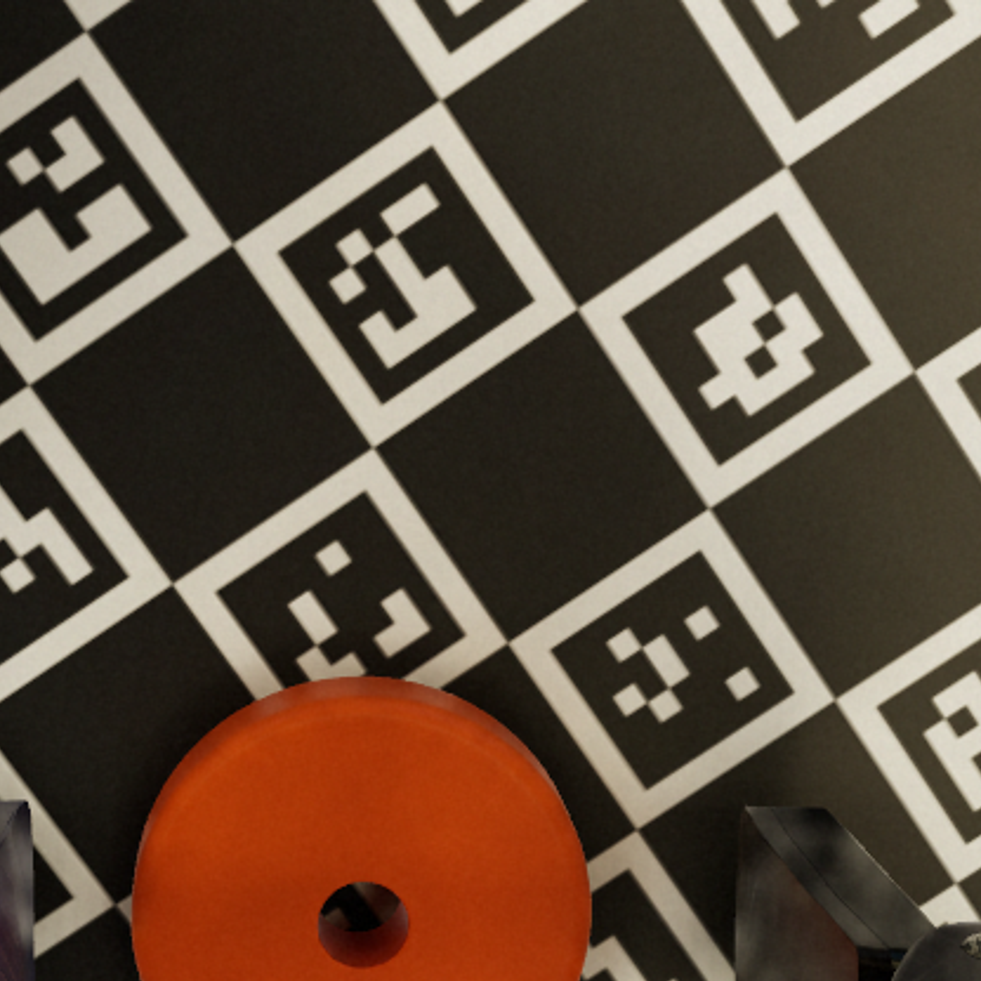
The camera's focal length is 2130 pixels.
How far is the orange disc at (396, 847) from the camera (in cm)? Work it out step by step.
Physical size ≈ 3.6 cm
Endpoints: (139, 847), (581, 847)
Apparent size = 581 - 139 = 442 px
Depth = focal length · physical size / apparent size = 2130 · 3.6 / 442 = 17.3 cm
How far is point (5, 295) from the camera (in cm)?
17.0
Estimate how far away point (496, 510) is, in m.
0.17
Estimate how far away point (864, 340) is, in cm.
17.3
